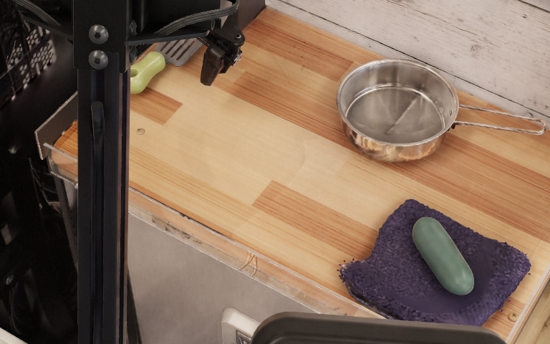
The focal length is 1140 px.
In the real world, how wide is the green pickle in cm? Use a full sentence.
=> Measured across, the green pickle comes to 2.4 cm.
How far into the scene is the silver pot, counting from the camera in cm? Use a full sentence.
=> Relative to the camera, the silver pot sits at a depth of 95.7 cm.
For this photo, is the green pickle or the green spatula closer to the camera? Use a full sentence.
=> Of the green pickle and the green spatula, nearest the camera position is the green pickle.
